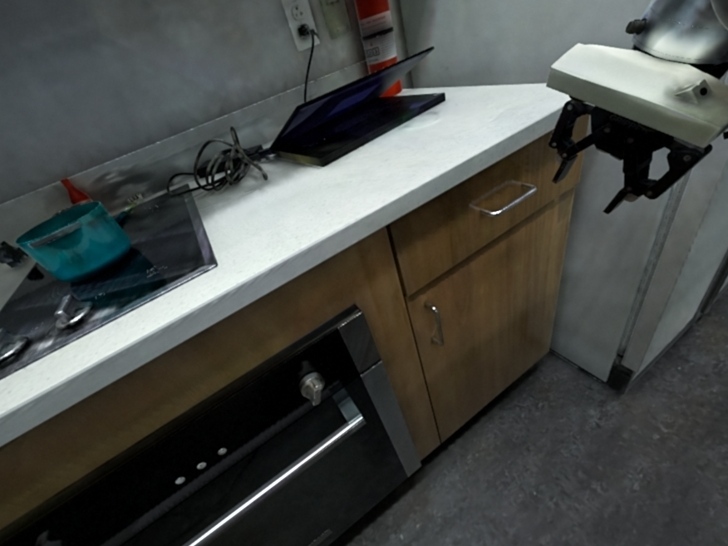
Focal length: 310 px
> Please report the distance between the lens and the spot at (691, 445).
Depth: 84.3 centimetres.
> Compare the hob knob located at (9, 342) with the cupboard door located at (484, 318): which one is closer to the camera?
The hob knob is the nearer one.
> Please report the distance between the lens and the black laptop located at (302, 139).
Looks like 70.6 centimetres.
> Which one is closer up, the oven door located at (297, 484) or the teal pot located at (83, 236)?
The teal pot is closest.
> Measure how far the teal pot located at (83, 236) and the oven door located at (297, 484) are from each other.
About 53.0 centimetres, straight-line.
> Which of these two is further from the camera: the spot at (52, 77), the fire extinguisher located at (367, 1)?
The more distant is the fire extinguisher located at (367, 1).
> What's the depth of the spot at (613, 226) in this frame?
Roughly 71.9 centimetres from the viewpoint.
> Which of the spot at (640, 406) or the spot at (361, 434) is the shorter distance from the camera?
That's the spot at (361, 434).
